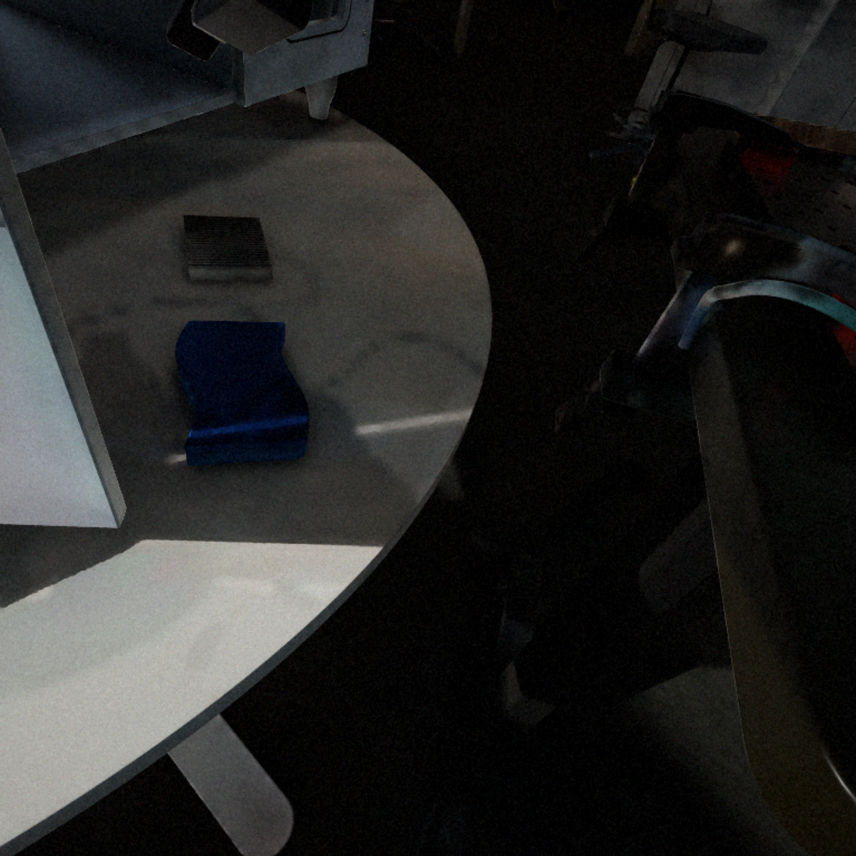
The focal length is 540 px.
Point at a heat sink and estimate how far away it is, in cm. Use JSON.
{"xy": [229, 256], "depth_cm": 42.1}
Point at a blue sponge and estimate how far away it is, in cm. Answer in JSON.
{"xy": [251, 372], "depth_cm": 33.0}
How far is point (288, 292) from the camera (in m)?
0.423
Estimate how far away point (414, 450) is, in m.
0.338
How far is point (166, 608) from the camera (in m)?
0.243
